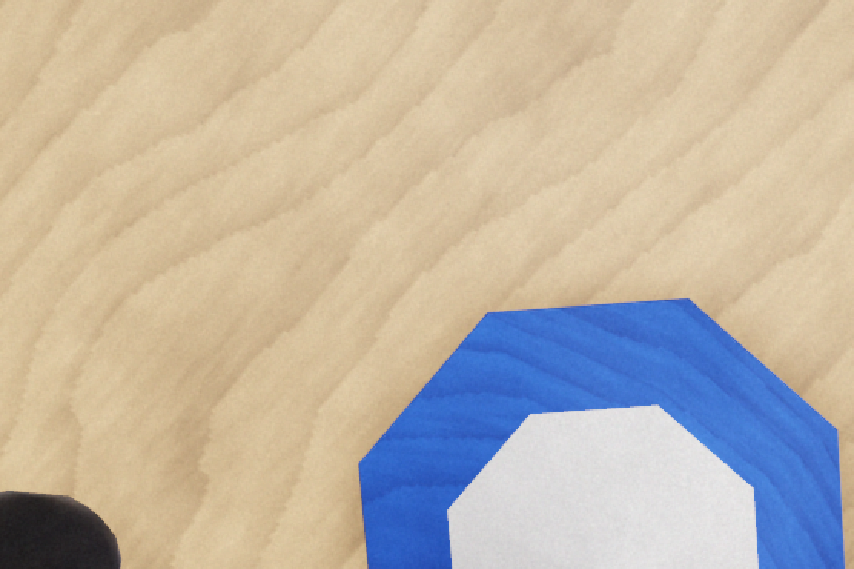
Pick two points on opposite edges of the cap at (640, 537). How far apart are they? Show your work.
Actual span ≈ 3.7 cm
Edges: (367, 557), (843, 523)
Span in pixels = √((843 − 367)² + (557 − 523)²) = 477 px
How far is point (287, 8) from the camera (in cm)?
12.4
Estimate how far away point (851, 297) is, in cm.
12.8
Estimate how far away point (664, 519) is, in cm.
9.6
